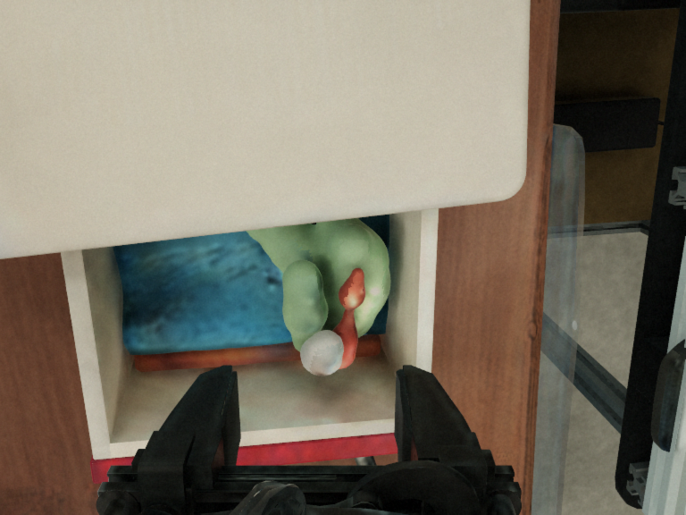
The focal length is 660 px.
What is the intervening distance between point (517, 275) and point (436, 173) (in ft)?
0.473

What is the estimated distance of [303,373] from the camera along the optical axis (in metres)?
0.253

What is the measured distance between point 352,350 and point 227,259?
0.056 metres

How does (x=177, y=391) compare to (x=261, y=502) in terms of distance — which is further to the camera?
(x=177, y=391)

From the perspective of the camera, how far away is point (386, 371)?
25.5 centimetres

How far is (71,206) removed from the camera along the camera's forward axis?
0.168 m

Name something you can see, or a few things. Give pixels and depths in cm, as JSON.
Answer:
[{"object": "green plush toy", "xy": [316, 258], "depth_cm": 21.9}]

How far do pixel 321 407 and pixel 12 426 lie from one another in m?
0.155

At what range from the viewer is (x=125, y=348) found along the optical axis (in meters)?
0.246

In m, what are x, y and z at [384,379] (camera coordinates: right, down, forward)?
(0.016, 0.046, 0.249)

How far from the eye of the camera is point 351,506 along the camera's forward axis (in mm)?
141

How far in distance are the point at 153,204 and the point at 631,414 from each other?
32.8cm

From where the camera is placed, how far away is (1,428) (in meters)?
0.293

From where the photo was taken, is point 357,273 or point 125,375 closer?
point 357,273

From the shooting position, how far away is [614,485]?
1235 millimetres

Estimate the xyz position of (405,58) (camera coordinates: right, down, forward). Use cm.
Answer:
(1.6, -5.1, 16.8)

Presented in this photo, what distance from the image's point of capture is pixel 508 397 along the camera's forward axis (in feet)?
1.083

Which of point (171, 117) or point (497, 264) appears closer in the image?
point (171, 117)
